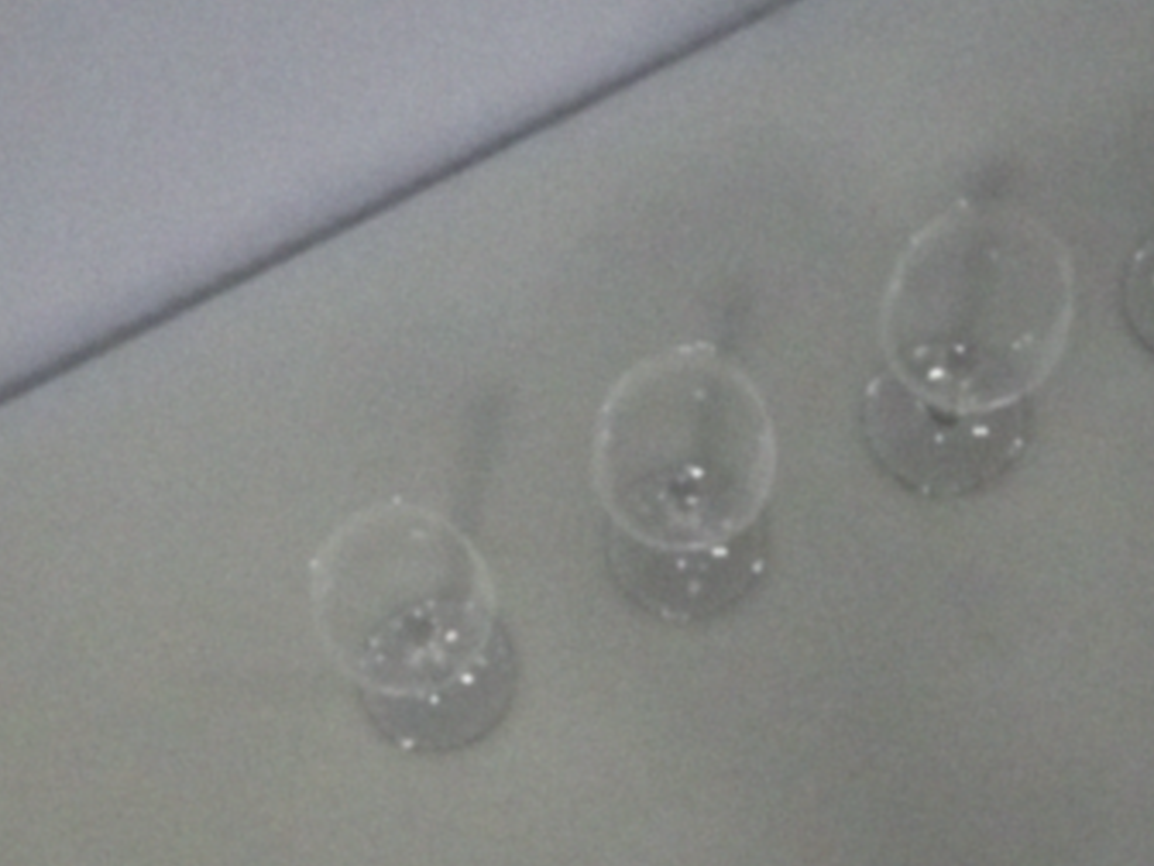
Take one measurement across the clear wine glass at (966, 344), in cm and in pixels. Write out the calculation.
Actual span ≈ 5.3 cm
Opposite edges: (883, 308), (1043, 377)
Apparent span = √((1043 - 883)² + (377 - 308)²) = 174 px
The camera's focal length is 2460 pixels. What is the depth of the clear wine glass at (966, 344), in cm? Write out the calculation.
Distance = focal length · actual span / apparent span = 2460 · 5.3 / 174 = 74.9 cm
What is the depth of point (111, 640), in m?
0.907
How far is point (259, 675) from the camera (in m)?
0.895
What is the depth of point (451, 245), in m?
0.918
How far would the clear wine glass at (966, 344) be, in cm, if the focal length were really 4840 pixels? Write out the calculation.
Distance = focal length · actual span / apparent span = 4840 · 5.3 / 174 = 147.4 cm
